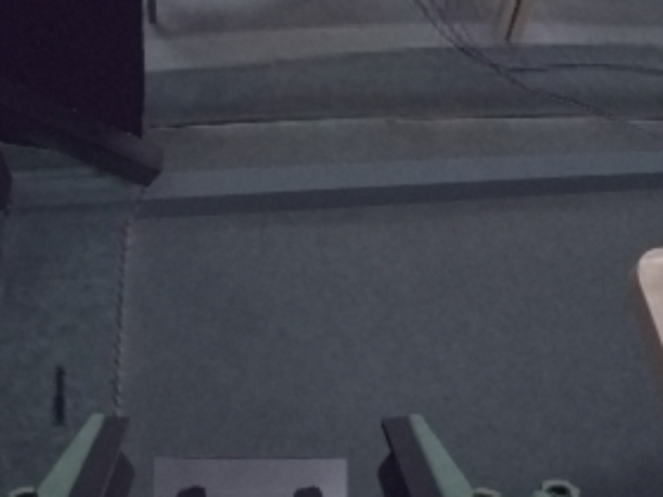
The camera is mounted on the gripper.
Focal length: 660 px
[INFO] range to the spot at pixel (88, 491): 148 millimetres
[INFO] distance the spot at pixel (88, 491) to the spot at pixel (654, 341): 307 millimetres
[INFO] distance from the spot at pixel (406, 474) to the spot at pixel (200, 491): 92 millimetres
